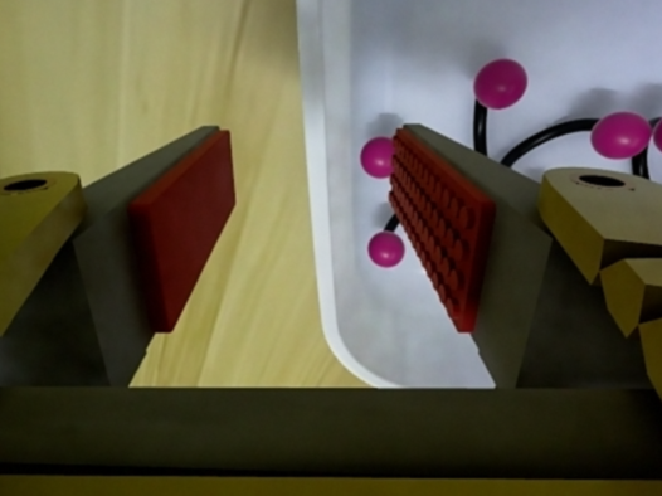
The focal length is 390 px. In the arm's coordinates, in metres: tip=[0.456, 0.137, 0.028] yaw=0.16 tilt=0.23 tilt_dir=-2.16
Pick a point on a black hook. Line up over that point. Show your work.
Black hook: pixel (614, 137)
Where the gripper would land: (330, 116)
Gap right in the picture ≈ 0.110 m
Gap up in the picture ≈ -0.013 m
Picture right, in the arm's axes = (cos(yaw), sin(yaw)) = (cos(0.16), sin(0.16)) = (0.987, 0.159)
Picture up, in the arm's axes = (-sin(yaw), cos(yaw)) = (-0.159, 0.987)
Move = gap right · picture right + gap up · picture up = 0.110 · (0.987, 0.159) + (-0.013) · (-0.159, 0.987) = (0.111, 0.005) m
Target = tip + move = (0.456, 0.137) + (0.111, 0.005) = (0.567, 0.142) m
Distance to move = √(0.111² + 0.005²) = 0.111 m
Lined up to begin with (within 0.02 m)? 0.111 ≥ 0.02, so no
